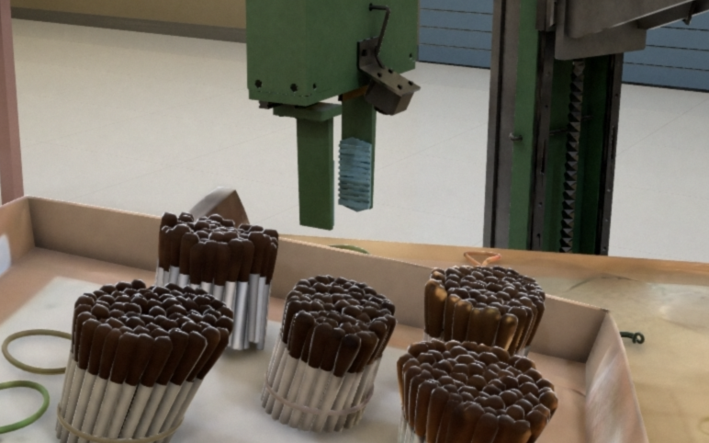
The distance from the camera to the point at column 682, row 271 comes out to 30.9 inches.
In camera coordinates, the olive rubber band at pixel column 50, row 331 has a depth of 21.8 inches.
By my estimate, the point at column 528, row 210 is 55.6 inches from the camera.
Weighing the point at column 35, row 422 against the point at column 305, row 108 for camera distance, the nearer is the point at column 35, row 422.
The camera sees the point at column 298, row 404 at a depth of 19.9 inches.
